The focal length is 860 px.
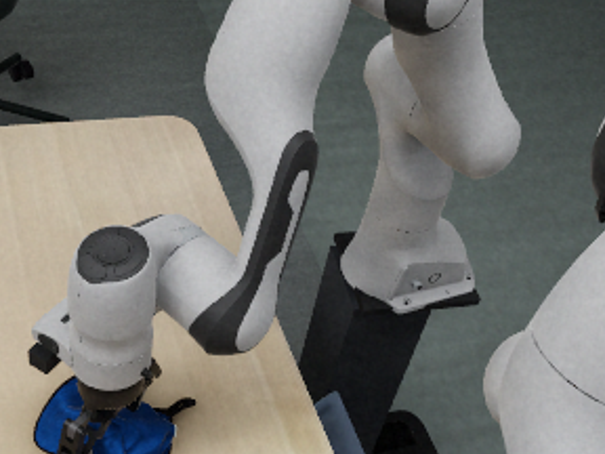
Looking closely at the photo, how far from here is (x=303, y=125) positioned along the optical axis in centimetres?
85.7

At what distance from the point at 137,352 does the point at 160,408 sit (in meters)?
0.251

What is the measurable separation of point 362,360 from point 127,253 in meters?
0.684

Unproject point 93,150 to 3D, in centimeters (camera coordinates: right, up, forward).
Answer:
(-35.3, 12.8, 150.2)

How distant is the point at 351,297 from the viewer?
4.456 ft

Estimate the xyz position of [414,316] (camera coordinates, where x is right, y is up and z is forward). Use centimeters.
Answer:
(18.4, -14.6, 139.5)

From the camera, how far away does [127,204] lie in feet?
4.662

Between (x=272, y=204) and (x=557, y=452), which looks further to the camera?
(x=272, y=204)

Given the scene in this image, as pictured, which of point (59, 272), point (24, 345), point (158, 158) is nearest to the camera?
point (24, 345)

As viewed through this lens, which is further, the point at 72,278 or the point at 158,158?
the point at 158,158

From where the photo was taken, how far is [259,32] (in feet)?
2.667

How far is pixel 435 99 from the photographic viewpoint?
3.512 feet

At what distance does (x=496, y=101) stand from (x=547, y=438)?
61.8cm

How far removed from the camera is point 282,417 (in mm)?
1175

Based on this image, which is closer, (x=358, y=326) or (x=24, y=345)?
(x=24, y=345)

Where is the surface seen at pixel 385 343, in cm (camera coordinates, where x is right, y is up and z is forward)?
(14.0, -19.6, 143.1)

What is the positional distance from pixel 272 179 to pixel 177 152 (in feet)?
2.349

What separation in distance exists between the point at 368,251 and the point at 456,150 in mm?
274

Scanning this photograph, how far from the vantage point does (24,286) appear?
4.156 feet

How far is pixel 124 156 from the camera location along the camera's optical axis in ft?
4.933

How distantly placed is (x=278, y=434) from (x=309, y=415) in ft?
0.182

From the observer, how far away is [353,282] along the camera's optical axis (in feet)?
4.458

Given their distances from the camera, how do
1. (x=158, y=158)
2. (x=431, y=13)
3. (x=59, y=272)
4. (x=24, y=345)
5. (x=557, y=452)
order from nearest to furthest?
(x=557, y=452)
(x=431, y=13)
(x=24, y=345)
(x=59, y=272)
(x=158, y=158)
